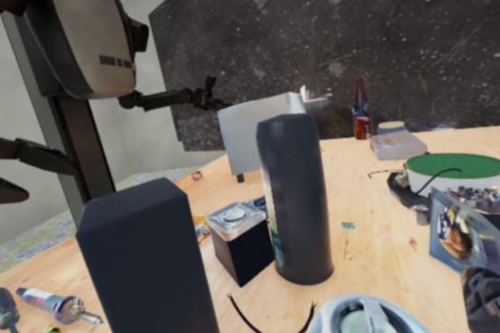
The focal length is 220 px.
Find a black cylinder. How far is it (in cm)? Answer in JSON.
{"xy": [284, 179], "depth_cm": 23.7}
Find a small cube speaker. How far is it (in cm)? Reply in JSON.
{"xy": [240, 225], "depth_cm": 29.4}
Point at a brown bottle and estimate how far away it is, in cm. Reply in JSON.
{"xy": [360, 110], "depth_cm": 83.0}
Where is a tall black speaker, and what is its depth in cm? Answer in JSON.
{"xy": [168, 274], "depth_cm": 15.0}
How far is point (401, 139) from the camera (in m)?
0.640
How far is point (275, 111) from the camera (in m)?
0.554
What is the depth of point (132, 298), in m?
0.140
